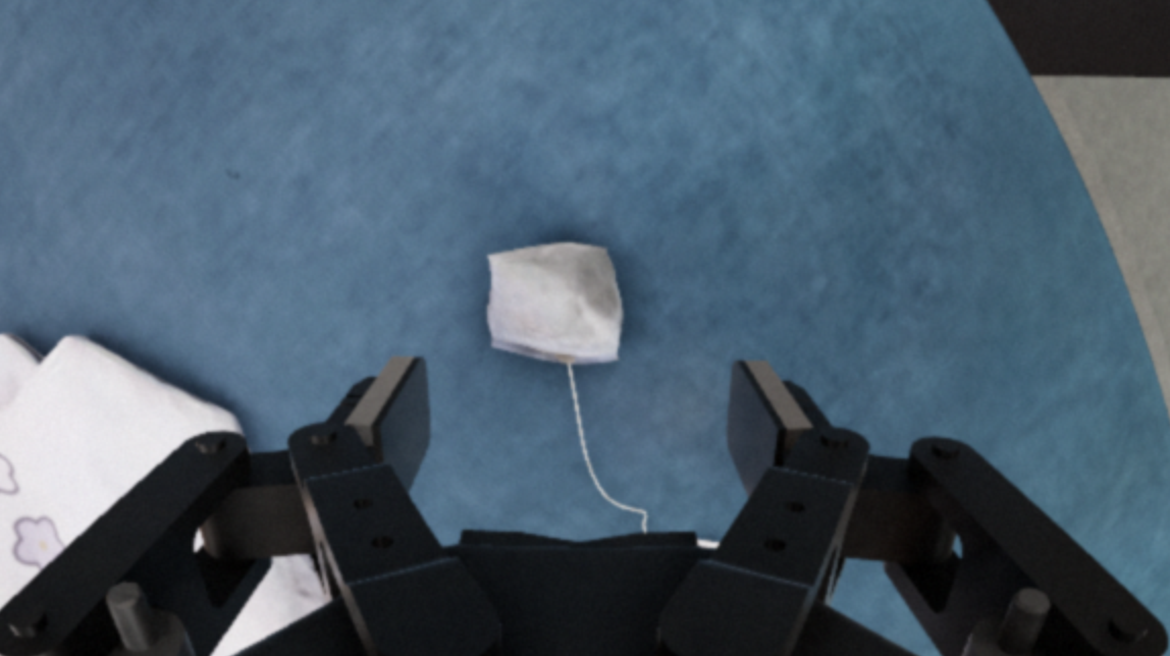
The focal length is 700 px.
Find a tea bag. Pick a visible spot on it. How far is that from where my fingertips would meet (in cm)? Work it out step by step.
Where the fingertips would meet: at (578, 399), depth: about 15.4 cm
Tea bag: at (549, 306), depth: about 22.8 cm
Ahead = object depth - fingertip depth = 22.8 - 15.4 = 7.4 cm
Right of the fingertips: about -1.1 cm
Down from the fingertips: about -1.7 cm
Total distance = sqrt(ahead^2 + right^2 + down^2) = sqrt(7.4^2 + (-1.1)^2 + (-1.7)^2) = 7.7 cm
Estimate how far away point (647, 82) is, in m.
0.244
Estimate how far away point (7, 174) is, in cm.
24.4
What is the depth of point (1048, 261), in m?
0.263
